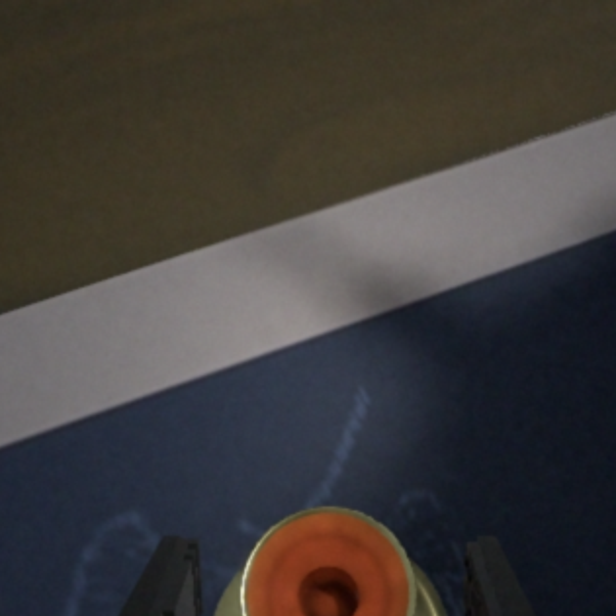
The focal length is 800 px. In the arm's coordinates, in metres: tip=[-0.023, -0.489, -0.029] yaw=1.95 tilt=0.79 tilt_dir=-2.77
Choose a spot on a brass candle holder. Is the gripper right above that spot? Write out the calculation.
Brass candle holder: at (335, 615)
Where the gripper would land: (329, 589)
Error right in the picture ≈ 0.001 m
Error up in the picture ≈ -0.005 m
Picture right, in the arm's axes = (cos(yaw), sin(yaw)) = (cos(1.95), sin(1.95)) = (-0.370, 0.929)
Picture up, in the arm's axes = (-sin(yaw), cos(yaw)) = (-0.929, -0.370)
Move = error right × picture right + error up × picture up = 0.001 × (-0.370, 0.929) + (-0.005) × (-0.929, -0.370) = (0.004, 0.003) m
Goal = tip + move = (-0.023, -0.489) + (0.004, 0.003) = (-0.019, -0.486) m
Length of the move = √(0.004² + 0.003²) = 0.005 m
Lined up (within 0.02 m)? 0.005 < 0.02, so yes
